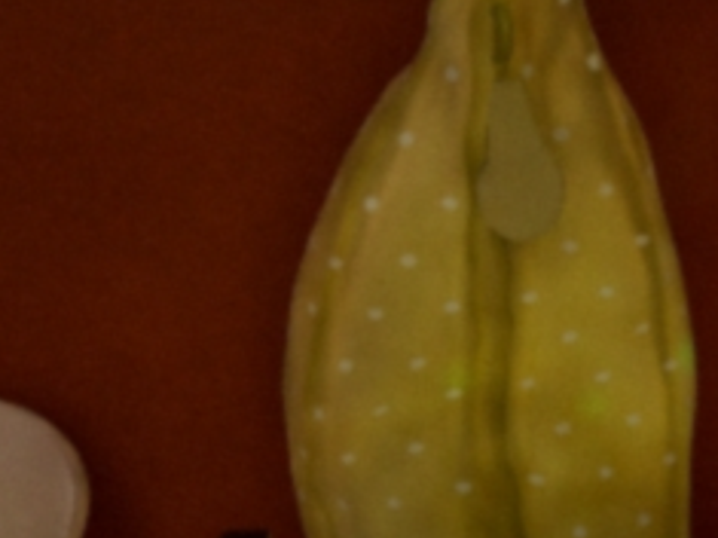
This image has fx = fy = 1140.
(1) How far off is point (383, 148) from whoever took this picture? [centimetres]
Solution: 19.3
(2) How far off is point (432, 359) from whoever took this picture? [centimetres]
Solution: 20.7
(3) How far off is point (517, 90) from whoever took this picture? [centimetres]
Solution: 17.8
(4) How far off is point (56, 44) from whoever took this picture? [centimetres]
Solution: 22.9
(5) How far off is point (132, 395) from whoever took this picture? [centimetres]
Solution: 25.9
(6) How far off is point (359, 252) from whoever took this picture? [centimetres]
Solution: 20.0
